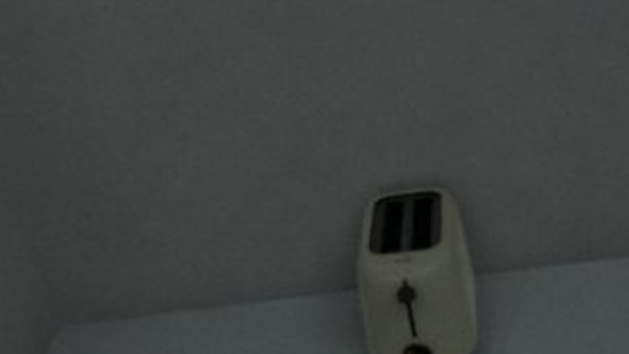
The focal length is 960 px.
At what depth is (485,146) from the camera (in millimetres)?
1248

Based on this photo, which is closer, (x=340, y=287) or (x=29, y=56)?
(x=29, y=56)

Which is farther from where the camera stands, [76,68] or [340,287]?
[340,287]

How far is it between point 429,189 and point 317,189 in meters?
0.15

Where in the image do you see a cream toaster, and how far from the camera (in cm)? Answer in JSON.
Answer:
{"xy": [399, 279], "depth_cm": 112.2}

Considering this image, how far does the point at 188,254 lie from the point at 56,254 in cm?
19.9

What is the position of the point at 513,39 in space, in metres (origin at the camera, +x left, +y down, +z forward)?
(-0.241, -0.166, 1.175)

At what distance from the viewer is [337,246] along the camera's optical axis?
1.34 m

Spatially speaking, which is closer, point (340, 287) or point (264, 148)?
point (264, 148)

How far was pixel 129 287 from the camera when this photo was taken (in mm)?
1413

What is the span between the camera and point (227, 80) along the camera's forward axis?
1235 mm

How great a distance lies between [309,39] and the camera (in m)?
1.20

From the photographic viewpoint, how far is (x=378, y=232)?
120.9cm

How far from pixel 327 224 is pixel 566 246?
323 millimetres

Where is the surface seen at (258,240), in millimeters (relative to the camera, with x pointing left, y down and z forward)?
(79, 89, 1352)

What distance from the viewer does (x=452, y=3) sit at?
1.16 meters

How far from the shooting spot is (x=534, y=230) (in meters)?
1.30

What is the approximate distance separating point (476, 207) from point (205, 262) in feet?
1.29
